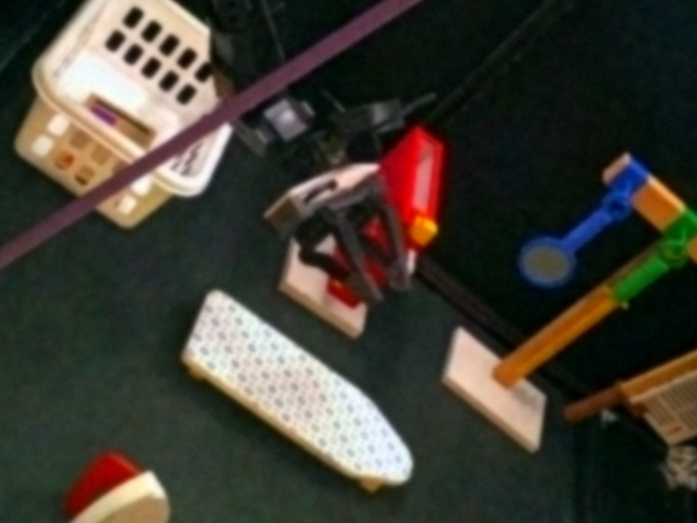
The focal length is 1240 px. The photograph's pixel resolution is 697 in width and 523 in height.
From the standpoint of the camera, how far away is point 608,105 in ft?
4.68

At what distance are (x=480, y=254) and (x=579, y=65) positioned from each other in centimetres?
29.4

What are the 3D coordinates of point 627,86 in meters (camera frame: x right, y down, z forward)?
(0.319, -0.200, 1.409)

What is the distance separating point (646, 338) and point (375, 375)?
40.6cm

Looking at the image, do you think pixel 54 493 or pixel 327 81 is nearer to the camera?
pixel 54 493

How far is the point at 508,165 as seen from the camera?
1499mm

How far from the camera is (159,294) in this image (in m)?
1.27

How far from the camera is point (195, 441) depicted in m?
1.18

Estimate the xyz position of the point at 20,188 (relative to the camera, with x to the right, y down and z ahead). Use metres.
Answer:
(-0.326, -0.073, 1.232)

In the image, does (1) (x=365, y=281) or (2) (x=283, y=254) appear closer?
(1) (x=365, y=281)

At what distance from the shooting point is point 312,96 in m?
1.50

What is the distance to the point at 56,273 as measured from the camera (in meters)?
1.20

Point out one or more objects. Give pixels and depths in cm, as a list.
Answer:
- white plastic basket (111,81): 142.0 cm
- magnifying glass (545,264): 138.6 cm
- white toy ironing board (211,352): 121.1 cm

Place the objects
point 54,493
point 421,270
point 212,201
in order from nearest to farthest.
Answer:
1. point 54,493
2. point 212,201
3. point 421,270

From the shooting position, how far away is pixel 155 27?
1.49 meters

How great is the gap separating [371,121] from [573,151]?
0.49 m

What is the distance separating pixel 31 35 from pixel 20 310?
0.38 metres

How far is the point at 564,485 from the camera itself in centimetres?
152.9
